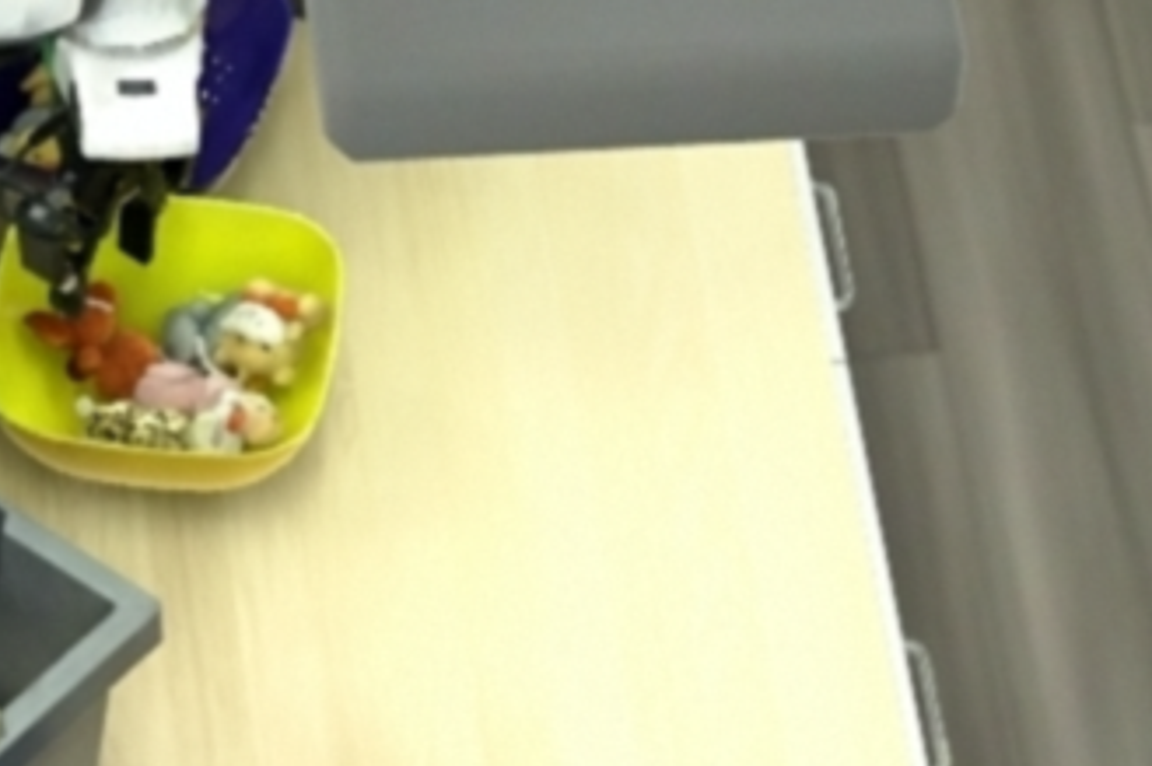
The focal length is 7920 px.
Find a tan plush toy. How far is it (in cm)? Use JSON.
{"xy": [264, 358], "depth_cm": 450.2}
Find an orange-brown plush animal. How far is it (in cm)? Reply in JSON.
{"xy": [120, 348], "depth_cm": 452.0}
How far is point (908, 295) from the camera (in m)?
5.835
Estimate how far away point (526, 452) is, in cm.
453.6
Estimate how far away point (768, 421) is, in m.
4.559
